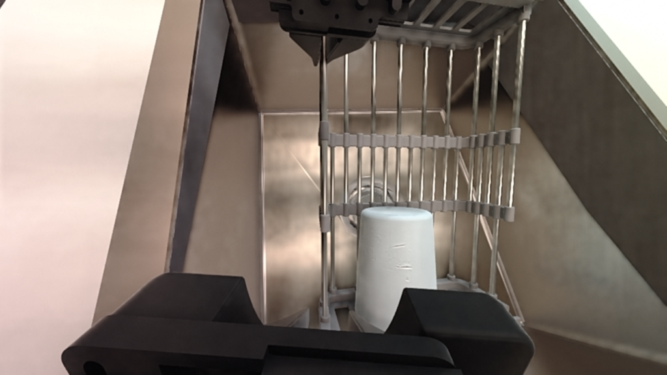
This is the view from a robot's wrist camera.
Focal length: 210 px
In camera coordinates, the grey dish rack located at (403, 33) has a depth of 25.3cm.
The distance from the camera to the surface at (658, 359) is 18.5cm.
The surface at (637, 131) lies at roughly 18.9cm from the camera.
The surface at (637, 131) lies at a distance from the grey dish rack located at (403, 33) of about 24.0cm.
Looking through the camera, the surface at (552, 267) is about 26.1cm away.
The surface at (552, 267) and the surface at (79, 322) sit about 41.5cm from each other.
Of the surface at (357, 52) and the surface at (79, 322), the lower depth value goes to the surface at (79, 322).
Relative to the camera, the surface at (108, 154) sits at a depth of 11.1cm.
